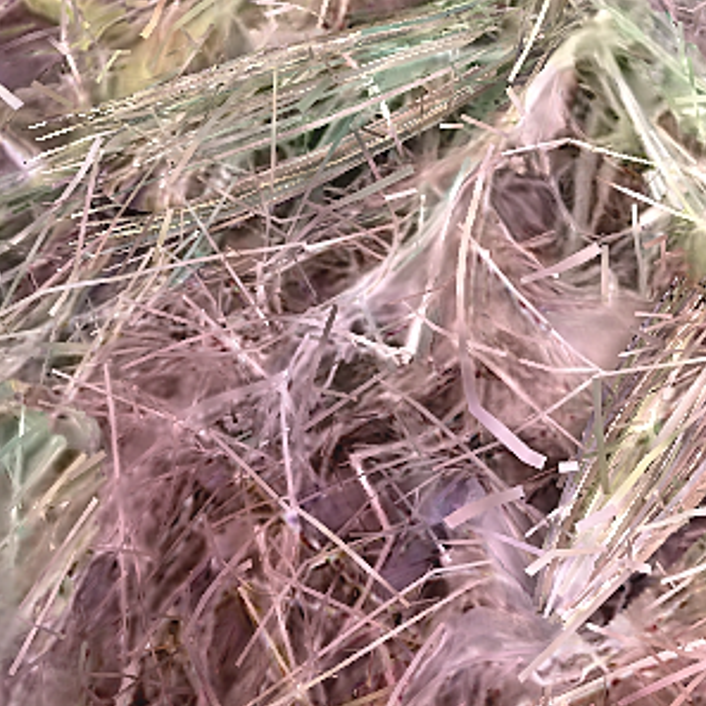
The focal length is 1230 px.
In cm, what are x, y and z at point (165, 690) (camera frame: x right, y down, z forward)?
(-7.4, 13.2, 49.5)

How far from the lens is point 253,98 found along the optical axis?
58.3 cm

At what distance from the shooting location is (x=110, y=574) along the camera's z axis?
1.673 ft

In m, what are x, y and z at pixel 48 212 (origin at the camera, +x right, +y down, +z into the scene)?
(-0.146, -0.068, 0.592)

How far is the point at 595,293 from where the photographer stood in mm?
538

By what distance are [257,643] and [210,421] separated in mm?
90

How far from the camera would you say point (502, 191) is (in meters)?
0.496

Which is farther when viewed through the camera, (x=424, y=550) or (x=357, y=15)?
(x=357, y=15)

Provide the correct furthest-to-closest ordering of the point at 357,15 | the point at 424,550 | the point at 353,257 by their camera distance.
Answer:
the point at 357,15, the point at 353,257, the point at 424,550

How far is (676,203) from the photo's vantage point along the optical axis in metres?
0.565

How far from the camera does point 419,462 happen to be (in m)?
0.494

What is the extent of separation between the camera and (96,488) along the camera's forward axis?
517mm

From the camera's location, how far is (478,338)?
49.6 centimetres

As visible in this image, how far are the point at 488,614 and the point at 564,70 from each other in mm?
226

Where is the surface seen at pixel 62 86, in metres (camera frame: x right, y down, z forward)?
(-0.148, -0.136, 0.622)

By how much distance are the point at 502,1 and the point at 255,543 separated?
0.337 metres

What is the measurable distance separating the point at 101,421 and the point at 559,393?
19.2 centimetres

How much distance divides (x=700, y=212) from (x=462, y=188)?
0.370 feet

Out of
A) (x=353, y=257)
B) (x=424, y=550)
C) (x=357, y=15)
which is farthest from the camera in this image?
(x=357, y=15)

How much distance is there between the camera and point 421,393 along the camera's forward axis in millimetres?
520

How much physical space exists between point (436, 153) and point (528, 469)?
179 mm

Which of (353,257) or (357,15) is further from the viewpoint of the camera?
(357,15)
